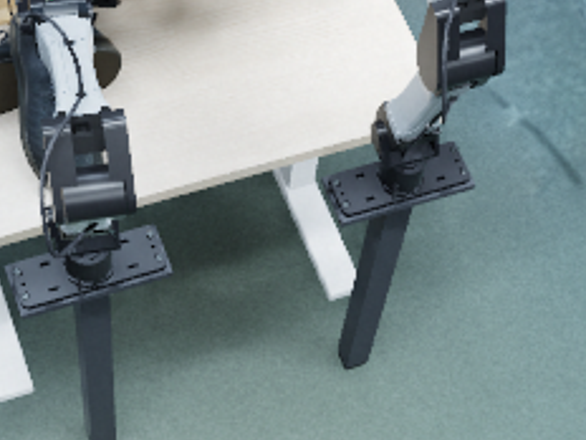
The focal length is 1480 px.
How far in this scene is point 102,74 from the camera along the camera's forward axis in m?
2.159

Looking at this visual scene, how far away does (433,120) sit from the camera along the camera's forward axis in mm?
1924

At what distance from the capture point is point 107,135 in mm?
1622

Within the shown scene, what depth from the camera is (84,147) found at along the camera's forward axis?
1.650 m

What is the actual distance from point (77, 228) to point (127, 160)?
0.237m

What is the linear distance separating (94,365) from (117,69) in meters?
0.441

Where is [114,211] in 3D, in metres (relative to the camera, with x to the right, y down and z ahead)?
(-0.197, -0.010, 1.656)

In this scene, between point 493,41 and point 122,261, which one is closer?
point 493,41

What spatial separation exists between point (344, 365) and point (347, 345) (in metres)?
0.070

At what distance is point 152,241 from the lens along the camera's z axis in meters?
2.036

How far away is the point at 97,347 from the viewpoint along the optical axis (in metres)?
2.181

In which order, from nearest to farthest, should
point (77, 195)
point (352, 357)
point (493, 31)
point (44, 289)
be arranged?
point (77, 195), point (493, 31), point (44, 289), point (352, 357)

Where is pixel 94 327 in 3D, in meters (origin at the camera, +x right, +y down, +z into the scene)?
(-0.282, 0.153, 2.123)

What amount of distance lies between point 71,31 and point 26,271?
0.402 m

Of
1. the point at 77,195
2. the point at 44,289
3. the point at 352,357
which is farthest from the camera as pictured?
the point at 352,357

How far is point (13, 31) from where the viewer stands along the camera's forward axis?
2.053 meters

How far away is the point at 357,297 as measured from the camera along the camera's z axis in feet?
7.960

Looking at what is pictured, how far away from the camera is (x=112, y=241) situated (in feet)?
6.391

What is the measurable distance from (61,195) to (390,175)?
21.94 inches

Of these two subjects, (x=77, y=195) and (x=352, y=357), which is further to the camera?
(x=352, y=357)

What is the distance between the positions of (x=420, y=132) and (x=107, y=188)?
0.510 metres

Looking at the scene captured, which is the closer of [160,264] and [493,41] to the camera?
[493,41]

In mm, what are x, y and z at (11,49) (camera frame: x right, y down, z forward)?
(-387, -235, 2069)
